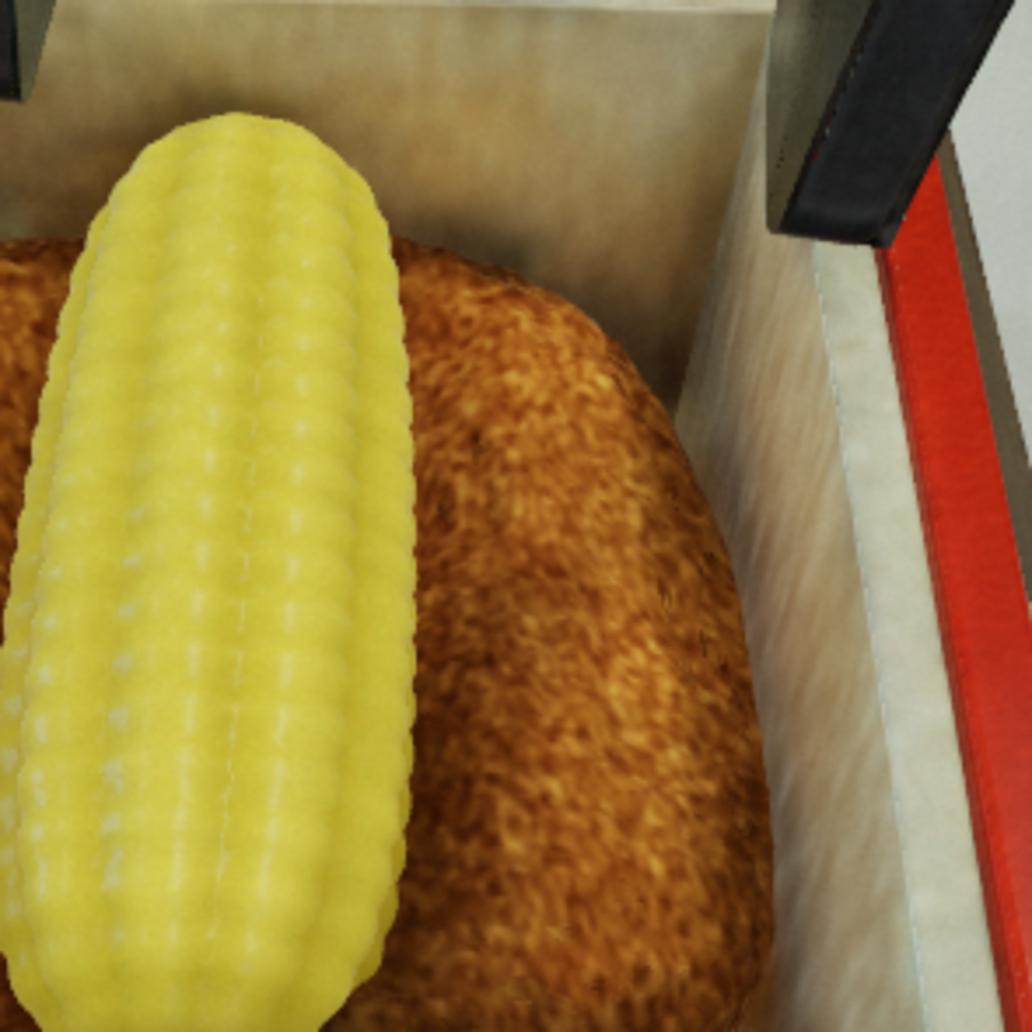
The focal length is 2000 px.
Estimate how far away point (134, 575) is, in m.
0.15
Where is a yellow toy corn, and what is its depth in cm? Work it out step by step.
Pixel: (281, 585)
Opposite edges: (10, 578), (411, 593)
Size in the image = sqrt((411 - 10)^2 + (593 - 578)^2) = 401 px
Physical size: about 3.3 cm
Distance = focal length * physical size / size in the image = 2000 * 3.3 / 401 = 16.5 cm
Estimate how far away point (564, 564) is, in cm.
18.5
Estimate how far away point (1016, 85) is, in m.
1.34
